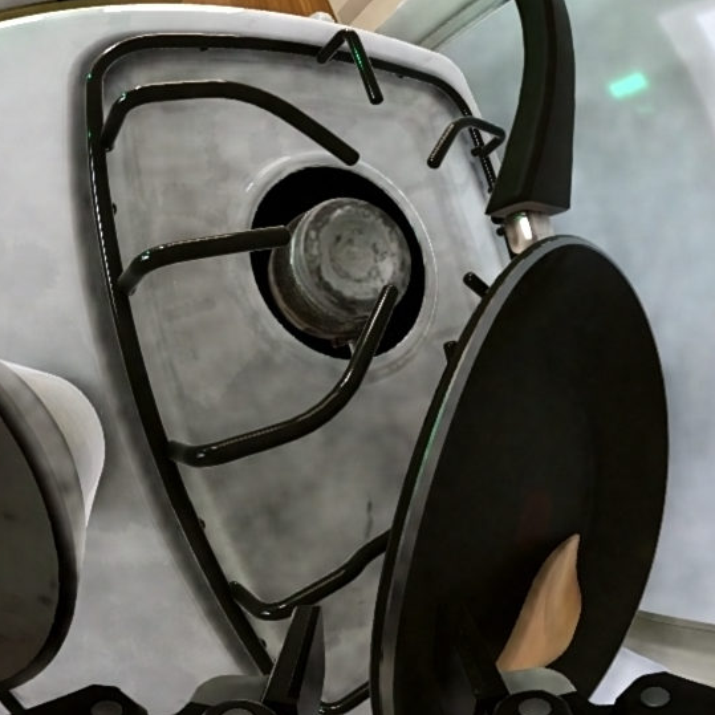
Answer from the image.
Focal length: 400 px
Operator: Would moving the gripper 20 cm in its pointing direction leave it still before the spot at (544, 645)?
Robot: No
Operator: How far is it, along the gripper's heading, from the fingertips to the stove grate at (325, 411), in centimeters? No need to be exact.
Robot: Approximately 3 cm
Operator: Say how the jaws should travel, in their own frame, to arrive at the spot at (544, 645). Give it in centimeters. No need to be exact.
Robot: Right: 8 cm / down: 6 cm / forward: 7 cm
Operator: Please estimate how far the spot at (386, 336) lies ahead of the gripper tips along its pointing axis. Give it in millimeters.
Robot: Approximately 185 mm
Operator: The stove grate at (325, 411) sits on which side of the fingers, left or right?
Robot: Left
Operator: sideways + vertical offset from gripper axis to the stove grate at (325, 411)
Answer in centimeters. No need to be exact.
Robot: Left: 2 cm / up: 5 cm
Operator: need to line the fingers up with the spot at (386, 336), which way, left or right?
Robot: Right
